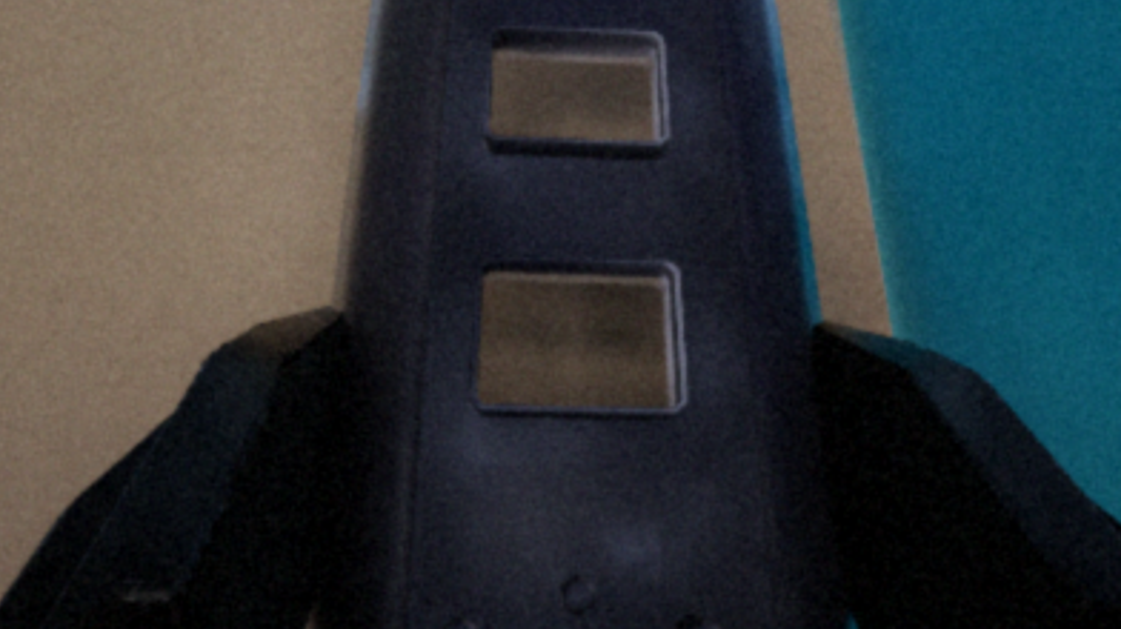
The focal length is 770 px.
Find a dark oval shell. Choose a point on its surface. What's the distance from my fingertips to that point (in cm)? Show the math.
Where the fingertips would meet: pixel (574, 325), depth ≈ 10.2 cm
Dark oval shell: pixel (561, 573), depth ≈ 8.9 cm
Forward = object depth - fingertip depth = 8.9 - 10.2 = -1.3 cm
Right of the fingertips ≈ -0.2 cm
Down from the fingertips ≈ 2.7 cm
Total distance = sqrt(forward^2 + right^2 + down^2) = sqrt((-1.3)^2 + (-0.2)^2 + 2.7^2) = 3.0 cm
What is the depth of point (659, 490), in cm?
9.4
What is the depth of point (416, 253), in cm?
8.8
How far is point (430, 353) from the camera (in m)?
0.099
